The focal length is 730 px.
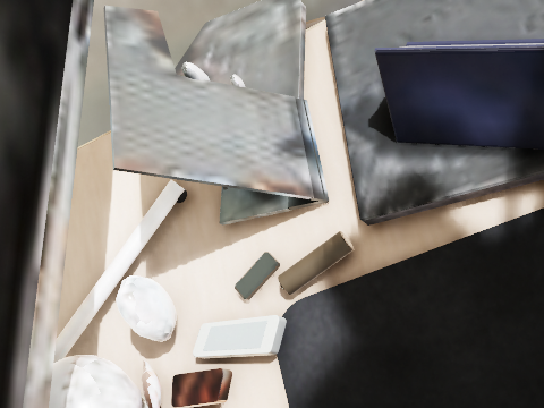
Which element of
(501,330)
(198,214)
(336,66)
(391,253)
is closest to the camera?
(501,330)

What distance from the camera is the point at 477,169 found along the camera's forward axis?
0.408 meters

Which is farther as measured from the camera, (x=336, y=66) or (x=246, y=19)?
(x=246, y=19)

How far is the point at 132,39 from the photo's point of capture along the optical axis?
430 millimetres

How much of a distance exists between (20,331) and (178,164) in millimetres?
123

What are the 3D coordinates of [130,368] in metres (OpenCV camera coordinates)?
(-0.095, 0.112, 0.491)

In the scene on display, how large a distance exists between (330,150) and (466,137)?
0.304 ft

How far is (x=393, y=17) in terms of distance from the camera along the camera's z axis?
18.01 inches

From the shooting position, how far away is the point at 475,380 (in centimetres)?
38.8

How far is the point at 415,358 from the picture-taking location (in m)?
0.405

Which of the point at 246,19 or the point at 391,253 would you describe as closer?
the point at 391,253

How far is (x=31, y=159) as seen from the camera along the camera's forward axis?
40.0 centimetres

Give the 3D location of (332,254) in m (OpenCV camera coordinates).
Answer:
(0.036, 0.030, 0.434)

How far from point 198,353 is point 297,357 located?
2.56 inches

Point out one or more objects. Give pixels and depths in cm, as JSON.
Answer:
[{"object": "small dark block", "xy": [254, 278], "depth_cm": 46.0}, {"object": "white rectangular slab", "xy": [265, 340], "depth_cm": 43.6}, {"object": "dark reddish-brown slab", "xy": [198, 390], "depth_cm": 45.1}, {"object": "grey stand", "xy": [163, 117], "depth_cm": 41.8}, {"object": "brown rectangular block", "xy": [297, 271], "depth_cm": 44.0}]

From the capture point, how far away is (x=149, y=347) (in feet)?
1.606

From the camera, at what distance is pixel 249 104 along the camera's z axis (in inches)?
17.94

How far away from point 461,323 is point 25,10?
29.8 centimetres
